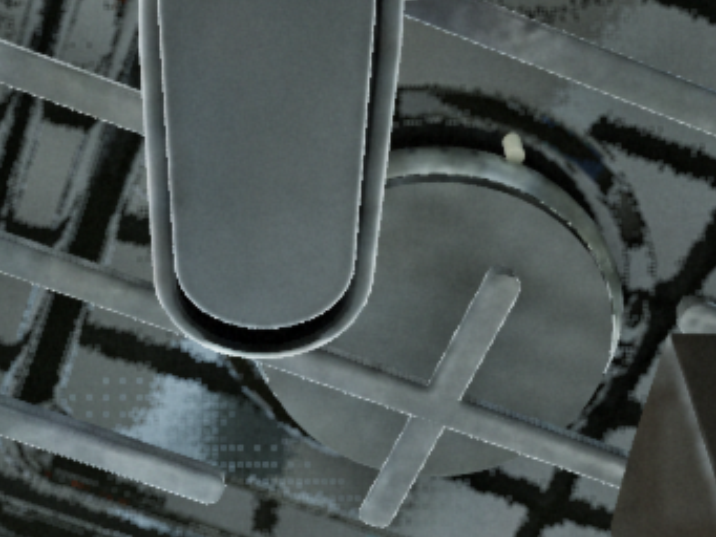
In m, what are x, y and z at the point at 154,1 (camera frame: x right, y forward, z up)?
(-0.022, 0.125, 0.028)

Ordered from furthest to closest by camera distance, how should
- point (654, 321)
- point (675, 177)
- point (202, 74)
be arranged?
point (654, 321) → point (675, 177) → point (202, 74)

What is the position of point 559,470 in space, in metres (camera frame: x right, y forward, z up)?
(0.067, 0.413, -0.068)

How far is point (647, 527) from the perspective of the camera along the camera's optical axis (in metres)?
0.084

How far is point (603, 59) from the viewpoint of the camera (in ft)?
0.906

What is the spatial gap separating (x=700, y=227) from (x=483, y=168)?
0.076 meters

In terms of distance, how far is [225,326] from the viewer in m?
0.168

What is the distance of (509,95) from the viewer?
0.345 meters

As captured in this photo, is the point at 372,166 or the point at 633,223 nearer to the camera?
the point at 372,166

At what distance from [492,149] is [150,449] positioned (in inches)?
5.10

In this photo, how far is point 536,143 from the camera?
349 millimetres

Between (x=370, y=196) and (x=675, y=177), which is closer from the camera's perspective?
(x=370, y=196)

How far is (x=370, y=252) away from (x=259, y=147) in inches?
1.00

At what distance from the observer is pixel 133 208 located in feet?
1.199

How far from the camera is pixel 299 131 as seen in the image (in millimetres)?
136

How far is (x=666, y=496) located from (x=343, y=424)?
0.964 feet

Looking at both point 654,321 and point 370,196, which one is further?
point 654,321

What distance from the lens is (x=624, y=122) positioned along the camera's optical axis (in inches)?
13.79

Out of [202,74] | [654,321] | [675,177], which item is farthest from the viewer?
[654,321]

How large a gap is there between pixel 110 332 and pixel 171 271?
241mm

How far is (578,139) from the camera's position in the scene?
352mm

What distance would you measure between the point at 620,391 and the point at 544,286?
0.070 meters

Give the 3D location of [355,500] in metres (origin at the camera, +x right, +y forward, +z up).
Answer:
(-0.001, 0.422, -0.080)
